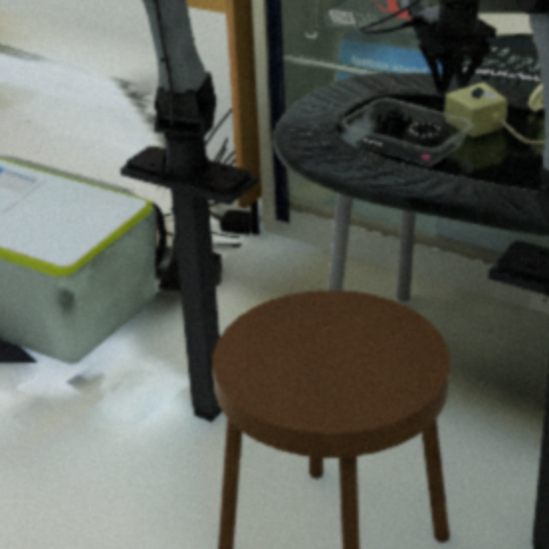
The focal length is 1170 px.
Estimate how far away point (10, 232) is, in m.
2.204
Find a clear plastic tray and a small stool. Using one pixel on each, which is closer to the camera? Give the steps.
Clear plastic tray: at (365, 125), depth ~ 193.6 cm
Small stool: at (349, 361), depth ~ 156.8 cm
Depths: 156.8 < 193.6
Answer: small stool
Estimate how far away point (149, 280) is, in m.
2.345
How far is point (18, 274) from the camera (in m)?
2.148
